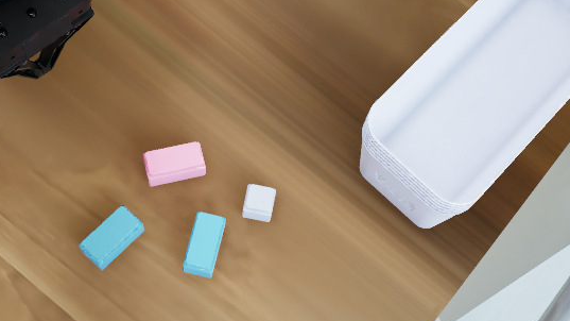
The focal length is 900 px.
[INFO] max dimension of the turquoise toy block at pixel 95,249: 4 cm.
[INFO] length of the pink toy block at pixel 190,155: 4 cm.
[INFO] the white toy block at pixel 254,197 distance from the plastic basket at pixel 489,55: 21 cm.
